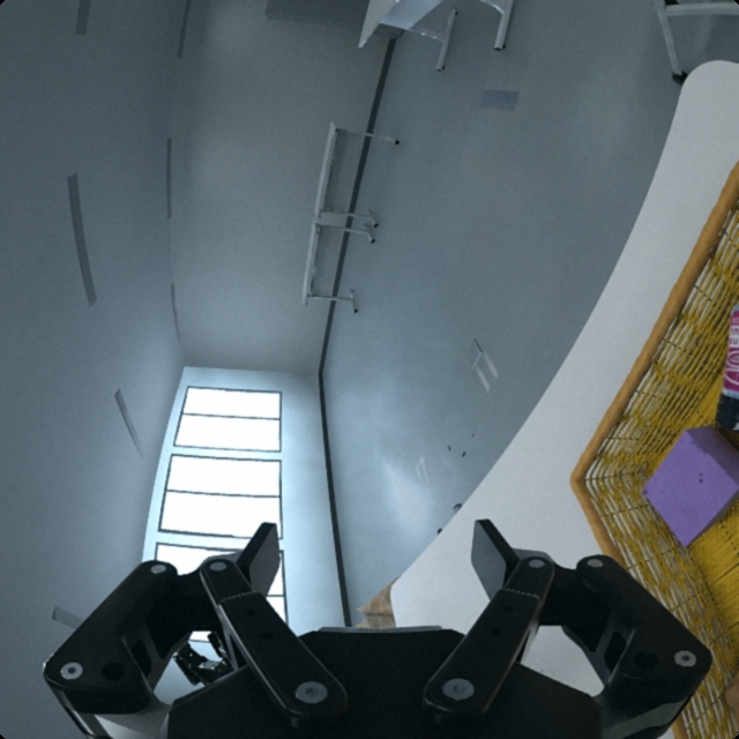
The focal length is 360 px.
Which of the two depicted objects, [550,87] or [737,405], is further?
[550,87]

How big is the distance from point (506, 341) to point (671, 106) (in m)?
1.28

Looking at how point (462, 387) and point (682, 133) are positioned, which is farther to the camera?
point (462, 387)

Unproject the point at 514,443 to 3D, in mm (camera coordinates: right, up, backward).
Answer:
(196, -101, -450)

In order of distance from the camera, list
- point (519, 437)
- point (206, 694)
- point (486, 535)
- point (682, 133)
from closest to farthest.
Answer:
1. point (206, 694)
2. point (486, 535)
3. point (682, 133)
4. point (519, 437)

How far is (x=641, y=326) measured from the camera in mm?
265

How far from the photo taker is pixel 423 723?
0.131 feet

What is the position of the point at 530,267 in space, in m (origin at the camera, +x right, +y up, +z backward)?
(0.733, 0.465, -1.470)

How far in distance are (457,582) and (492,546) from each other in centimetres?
54.6

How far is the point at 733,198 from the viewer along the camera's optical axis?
0.12 meters

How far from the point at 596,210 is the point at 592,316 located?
1.10 metres

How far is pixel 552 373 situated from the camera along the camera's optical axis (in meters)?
1.32

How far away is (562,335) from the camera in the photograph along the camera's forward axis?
4.175 ft

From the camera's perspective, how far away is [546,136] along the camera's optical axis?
1270 mm

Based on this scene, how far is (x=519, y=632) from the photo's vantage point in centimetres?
5.6

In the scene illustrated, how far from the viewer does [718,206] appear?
0.427 feet

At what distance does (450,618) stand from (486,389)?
1.39 metres
